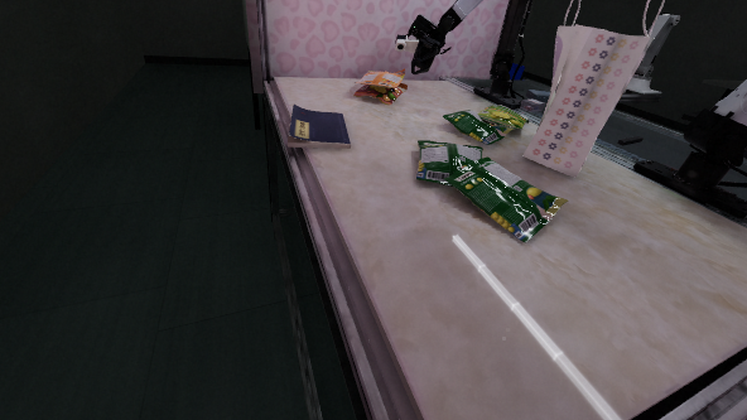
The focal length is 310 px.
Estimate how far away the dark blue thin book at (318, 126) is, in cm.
72.5
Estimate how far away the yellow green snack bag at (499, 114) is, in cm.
84.3
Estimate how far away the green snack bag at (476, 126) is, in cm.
80.6
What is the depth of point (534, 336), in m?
0.320
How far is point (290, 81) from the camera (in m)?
1.032
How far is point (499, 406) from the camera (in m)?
0.259
